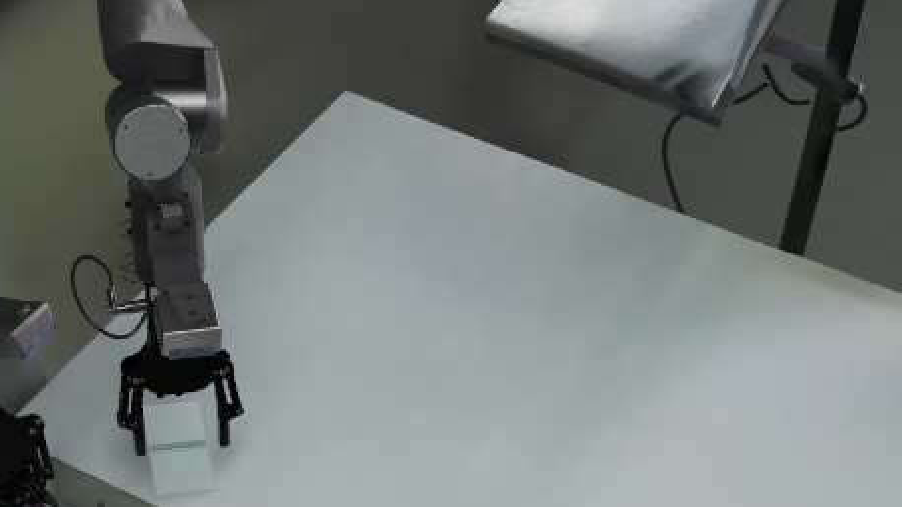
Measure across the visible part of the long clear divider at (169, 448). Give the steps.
Actual span ≈ 5.1 cm
Endpoints: (148, 453), (207, 442)
Span in the image = √((207 - 148)² + (453 - 442)²) = 60 px
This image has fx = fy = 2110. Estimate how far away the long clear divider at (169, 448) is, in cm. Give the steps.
Depth = focal length · actual span / span in the image = 2110 · 5.1 / 60 = 179.3 cm
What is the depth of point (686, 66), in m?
2.002
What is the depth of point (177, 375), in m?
1.700
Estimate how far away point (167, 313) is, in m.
1.556
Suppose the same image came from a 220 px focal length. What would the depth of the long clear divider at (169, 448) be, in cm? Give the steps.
Depth = focal length · actual span / span in the image = 220 · 5.1 / 60 = 18.7 cm
